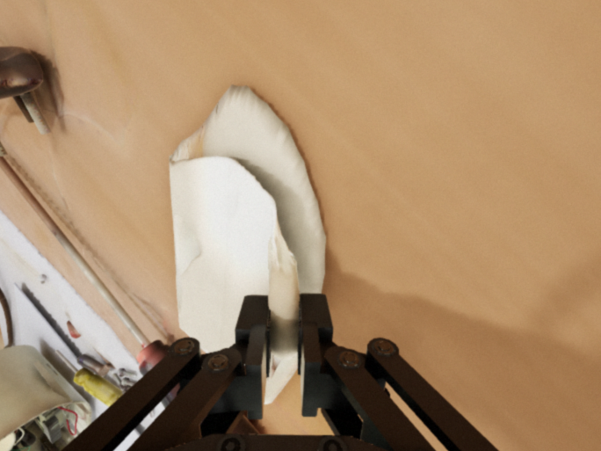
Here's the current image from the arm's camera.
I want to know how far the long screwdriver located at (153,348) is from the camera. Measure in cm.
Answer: 18.6
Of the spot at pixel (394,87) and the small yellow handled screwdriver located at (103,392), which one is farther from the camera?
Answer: small yellow handled screwdriver located at (103,392)
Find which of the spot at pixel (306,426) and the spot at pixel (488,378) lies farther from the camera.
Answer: spot at pixel (306,426)
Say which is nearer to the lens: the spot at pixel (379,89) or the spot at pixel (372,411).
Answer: spot at pixel (372,411)
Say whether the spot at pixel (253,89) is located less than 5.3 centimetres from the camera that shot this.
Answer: no
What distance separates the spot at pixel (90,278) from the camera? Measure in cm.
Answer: 19.7
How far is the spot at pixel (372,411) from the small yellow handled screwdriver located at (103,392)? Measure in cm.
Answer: 30.2
